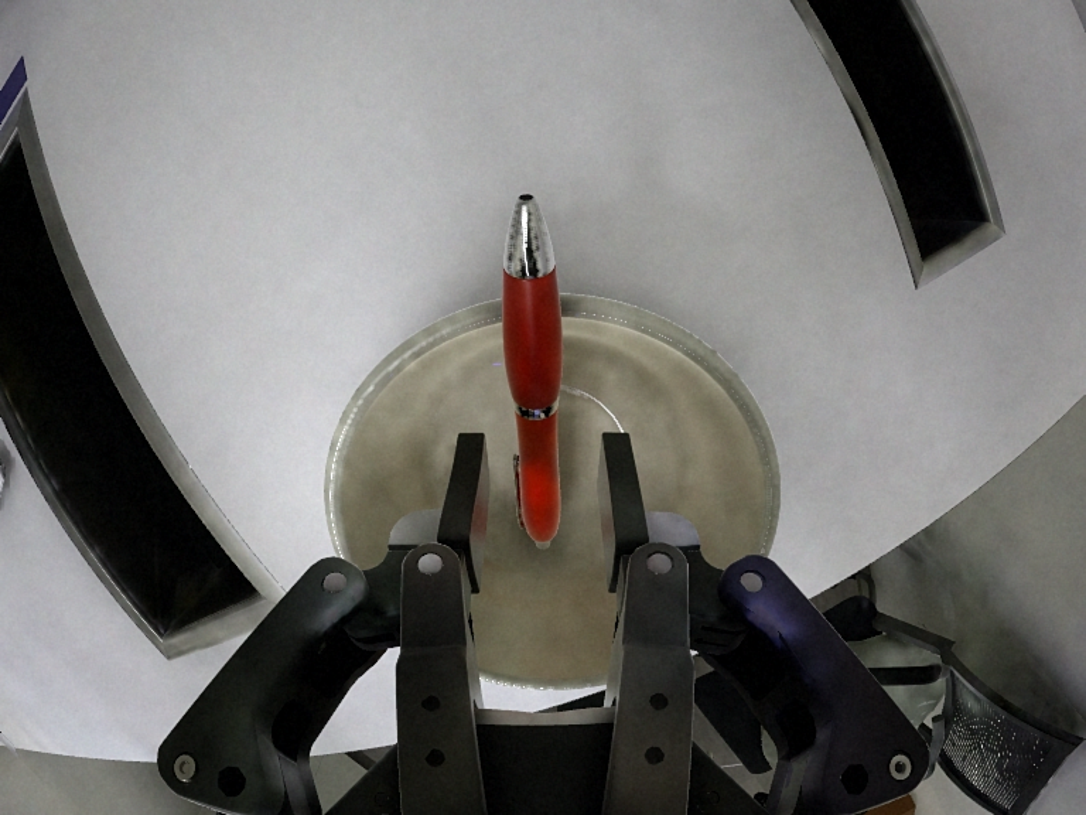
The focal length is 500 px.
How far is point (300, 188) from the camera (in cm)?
15.7
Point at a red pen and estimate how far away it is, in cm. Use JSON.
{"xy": [536, 316], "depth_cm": 9.6}
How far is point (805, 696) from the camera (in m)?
0.070
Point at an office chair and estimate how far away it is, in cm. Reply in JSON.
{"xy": [870, 624], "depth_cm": 68.0}
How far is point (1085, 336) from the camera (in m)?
0.164
